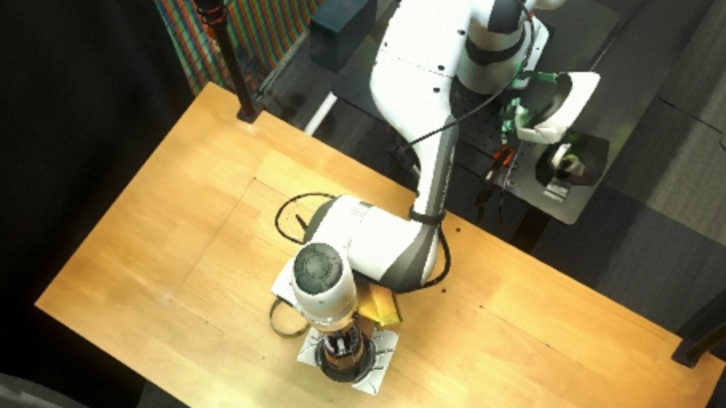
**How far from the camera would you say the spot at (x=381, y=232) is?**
1.18m

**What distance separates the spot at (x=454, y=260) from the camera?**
1.68m

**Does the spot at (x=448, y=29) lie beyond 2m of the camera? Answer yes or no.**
no

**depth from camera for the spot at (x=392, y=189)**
1.75m

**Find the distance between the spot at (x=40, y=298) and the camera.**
1.69m

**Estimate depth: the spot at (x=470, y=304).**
1.64m

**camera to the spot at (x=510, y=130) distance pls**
1.77m

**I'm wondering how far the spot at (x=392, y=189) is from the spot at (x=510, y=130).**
0.28m

